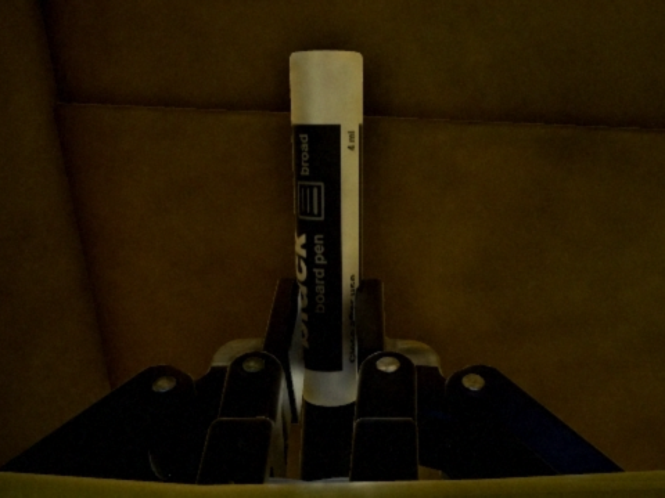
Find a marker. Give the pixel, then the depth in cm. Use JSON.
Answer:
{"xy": [324, 310], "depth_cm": 19.1}

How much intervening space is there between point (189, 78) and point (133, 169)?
0.034m

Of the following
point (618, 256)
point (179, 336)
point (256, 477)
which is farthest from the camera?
point (179, 336)

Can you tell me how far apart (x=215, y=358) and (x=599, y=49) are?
12.2cm

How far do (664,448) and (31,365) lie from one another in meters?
0.197

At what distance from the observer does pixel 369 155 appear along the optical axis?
209mm

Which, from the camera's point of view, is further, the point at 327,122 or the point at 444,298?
the point at 444,298

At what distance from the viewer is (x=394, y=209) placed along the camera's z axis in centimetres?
21.5

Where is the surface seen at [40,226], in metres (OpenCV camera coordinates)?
(-0.086, -0.007, 0.225)

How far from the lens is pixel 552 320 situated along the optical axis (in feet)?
0.720

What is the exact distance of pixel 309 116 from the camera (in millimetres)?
183

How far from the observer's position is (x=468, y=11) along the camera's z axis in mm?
189

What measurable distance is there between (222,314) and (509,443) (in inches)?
5.03

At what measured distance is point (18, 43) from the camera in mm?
208

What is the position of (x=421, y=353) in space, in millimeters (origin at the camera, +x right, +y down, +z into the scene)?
(21, 24, 172)

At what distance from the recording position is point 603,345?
0.719 feet

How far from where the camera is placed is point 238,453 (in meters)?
0.132

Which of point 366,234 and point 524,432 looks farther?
point 366,234
